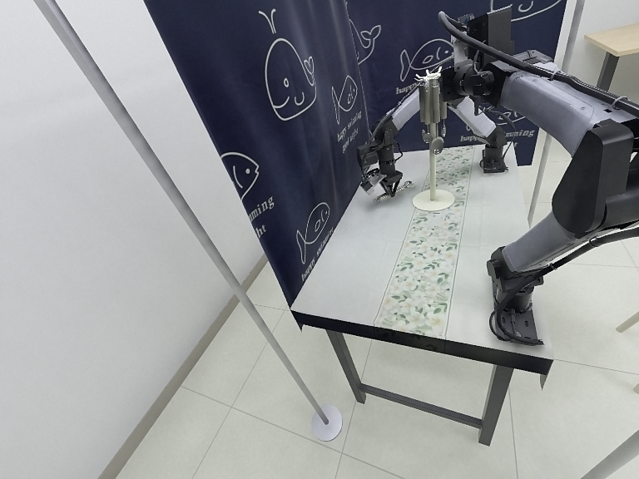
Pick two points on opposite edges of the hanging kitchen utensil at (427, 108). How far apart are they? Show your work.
True size ≈ 17.2 cm
Opposite edges: (427, 83), (427, 142)
Apparent size = 142 - 83 = 59 px
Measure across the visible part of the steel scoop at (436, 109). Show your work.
True size ≈ 20.7 cm
Opposite edges: (436, 84), (436, 154)
Apparent size = 154 - 84 = 70 px
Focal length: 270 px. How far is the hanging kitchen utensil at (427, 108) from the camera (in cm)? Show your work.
Depth = focal length * true size / apparent size = 270 * 17.2 / 59 = 78.7 cm
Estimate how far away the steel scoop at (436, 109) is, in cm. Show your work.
Depth = focal length * true size / apparent size = 270 * 20.7 / 70 = 79.8 cm
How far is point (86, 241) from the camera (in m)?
1.150
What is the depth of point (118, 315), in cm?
126.9
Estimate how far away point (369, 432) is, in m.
1.146
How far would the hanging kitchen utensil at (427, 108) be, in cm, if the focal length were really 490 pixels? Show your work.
Depth = focal length * true size / apparent size = 490 * 17.2 / 59 = 142.8 cm
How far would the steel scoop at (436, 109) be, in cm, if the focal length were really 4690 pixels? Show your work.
Depth = focal length * true size / apparent size = 4690 * 20.7 / 70 = 1386.9 cm
